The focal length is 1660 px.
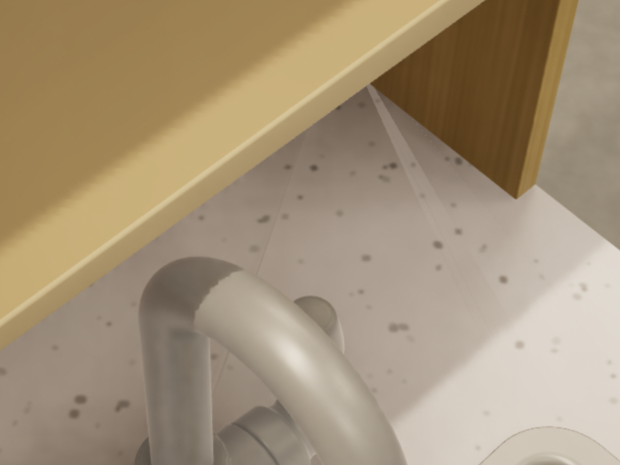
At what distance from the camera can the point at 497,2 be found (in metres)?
0.59

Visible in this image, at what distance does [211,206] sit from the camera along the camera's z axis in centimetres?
64.4

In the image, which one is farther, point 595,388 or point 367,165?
point 367,165

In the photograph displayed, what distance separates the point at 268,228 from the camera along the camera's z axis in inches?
25.15

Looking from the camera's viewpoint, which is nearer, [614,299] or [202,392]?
[202,392]

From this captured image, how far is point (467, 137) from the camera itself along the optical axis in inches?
25.61

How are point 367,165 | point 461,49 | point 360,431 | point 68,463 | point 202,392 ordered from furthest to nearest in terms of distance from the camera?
point 367,165
point 461,49
point 68,463
point 202,392
point 360,431

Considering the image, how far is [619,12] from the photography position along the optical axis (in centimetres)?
155.8

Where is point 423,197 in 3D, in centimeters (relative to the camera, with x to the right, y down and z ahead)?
(4.4, -1.4, 65.0)

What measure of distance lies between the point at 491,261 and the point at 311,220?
2.79 inches

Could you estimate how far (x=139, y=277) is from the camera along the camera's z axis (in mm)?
624

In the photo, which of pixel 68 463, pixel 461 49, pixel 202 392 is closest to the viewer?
pixel 202 392

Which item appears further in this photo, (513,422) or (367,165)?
(367,165)

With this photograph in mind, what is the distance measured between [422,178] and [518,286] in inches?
2.40

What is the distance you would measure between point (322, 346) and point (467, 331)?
0.793ft

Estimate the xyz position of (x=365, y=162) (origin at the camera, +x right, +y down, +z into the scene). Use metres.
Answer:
(0.022, -0.028, 0.660)

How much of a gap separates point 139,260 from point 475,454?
0.483 feet

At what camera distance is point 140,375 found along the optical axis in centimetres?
59.9

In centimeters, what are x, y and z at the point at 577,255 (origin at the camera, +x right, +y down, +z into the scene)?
(10.3, 0.9, 63.6)

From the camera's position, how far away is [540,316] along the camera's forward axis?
61.9 cm

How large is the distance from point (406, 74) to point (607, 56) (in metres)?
0.90

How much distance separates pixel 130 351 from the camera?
605mm

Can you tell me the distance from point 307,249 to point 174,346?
0.21m
